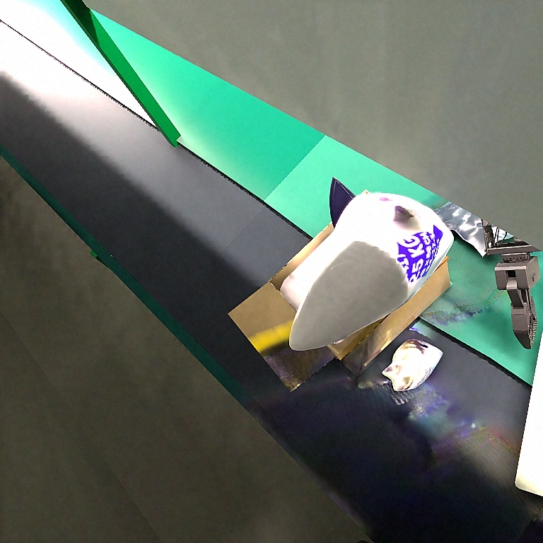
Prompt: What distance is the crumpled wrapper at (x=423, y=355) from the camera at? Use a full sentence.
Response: Seen from the camera, the crumpled wrapper at (x=423, y=355) lies at a depth of 1.10 metres.

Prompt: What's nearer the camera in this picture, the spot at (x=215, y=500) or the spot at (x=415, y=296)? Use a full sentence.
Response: Of the spot at (x=215, y=500) and the spot at (x=415, y=296), nearest the camera position is the spot at (x=415, y=296).

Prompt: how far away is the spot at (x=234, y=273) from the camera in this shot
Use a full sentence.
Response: The camera is separated from the spot at (x=234, y=273) by 1.40 metres.

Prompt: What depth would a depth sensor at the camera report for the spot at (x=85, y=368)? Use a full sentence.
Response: Measured from the camera, the spot at (x=85, y=368) is 2.29 metres away.

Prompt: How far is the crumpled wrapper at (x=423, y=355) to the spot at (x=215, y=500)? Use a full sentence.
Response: In the real scene, the crumpled wrapper at (x=423, y=355) and the spot at (x=215, y=500) are separated by 1.11 metres, point to point.

